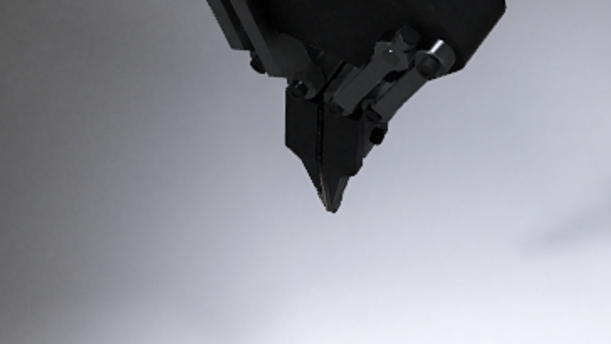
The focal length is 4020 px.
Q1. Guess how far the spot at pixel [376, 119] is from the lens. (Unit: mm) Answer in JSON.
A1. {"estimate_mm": 1150}

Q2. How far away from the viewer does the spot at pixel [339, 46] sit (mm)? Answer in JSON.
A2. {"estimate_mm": 1139}

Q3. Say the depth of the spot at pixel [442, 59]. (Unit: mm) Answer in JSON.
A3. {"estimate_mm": 1108}

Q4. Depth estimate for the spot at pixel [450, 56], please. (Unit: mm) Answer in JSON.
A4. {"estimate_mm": 1110}

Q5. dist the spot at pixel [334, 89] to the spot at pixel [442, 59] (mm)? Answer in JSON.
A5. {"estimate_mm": 57}

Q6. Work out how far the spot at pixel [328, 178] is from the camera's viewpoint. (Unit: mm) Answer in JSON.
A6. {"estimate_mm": 1197}

